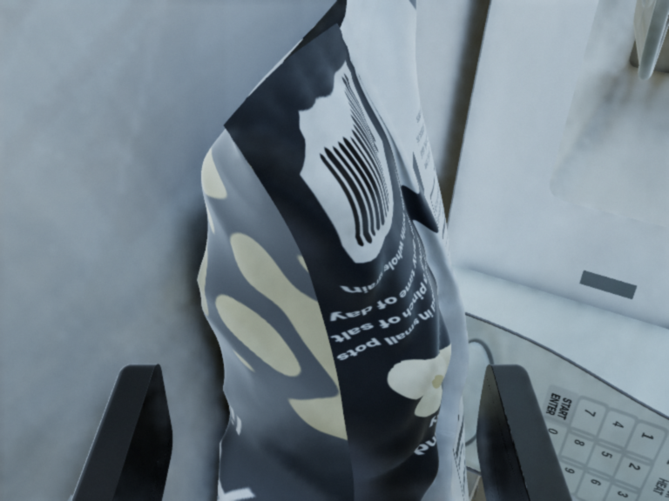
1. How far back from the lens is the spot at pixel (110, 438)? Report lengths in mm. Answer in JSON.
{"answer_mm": 101}
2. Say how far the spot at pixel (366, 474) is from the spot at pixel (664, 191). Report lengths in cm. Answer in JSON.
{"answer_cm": 23.0}
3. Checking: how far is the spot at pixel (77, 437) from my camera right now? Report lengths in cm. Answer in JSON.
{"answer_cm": 13.0}
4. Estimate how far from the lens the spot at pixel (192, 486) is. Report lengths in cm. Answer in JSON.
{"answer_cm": 18.1}
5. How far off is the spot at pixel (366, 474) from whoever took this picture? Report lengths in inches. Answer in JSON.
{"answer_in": 6.0}
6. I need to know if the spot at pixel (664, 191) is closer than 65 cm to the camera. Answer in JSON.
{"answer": true}
